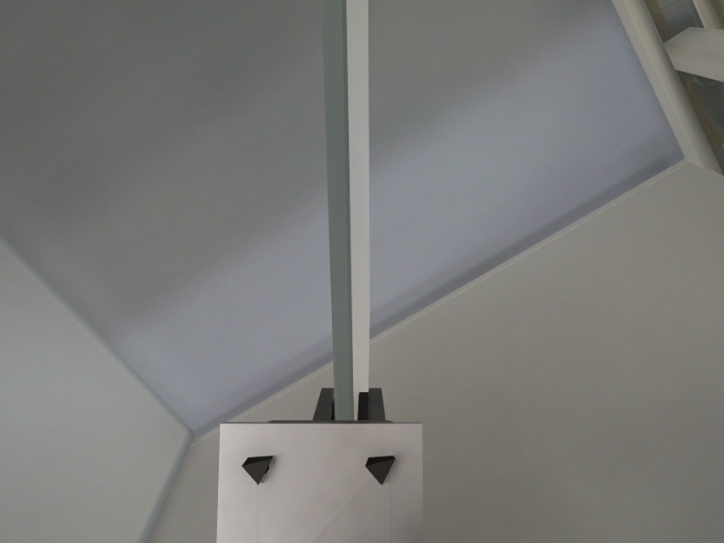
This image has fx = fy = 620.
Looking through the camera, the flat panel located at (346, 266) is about 134 mm away.
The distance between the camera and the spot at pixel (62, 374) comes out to 558 mm.
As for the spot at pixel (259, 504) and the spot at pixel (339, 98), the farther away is the spot at pixel (339, 98).
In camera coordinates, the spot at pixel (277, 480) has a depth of 82 mm.
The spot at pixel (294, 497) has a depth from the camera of 82 mm.
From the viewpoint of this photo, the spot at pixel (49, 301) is 592 mm away.
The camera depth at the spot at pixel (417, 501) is 81 mm.
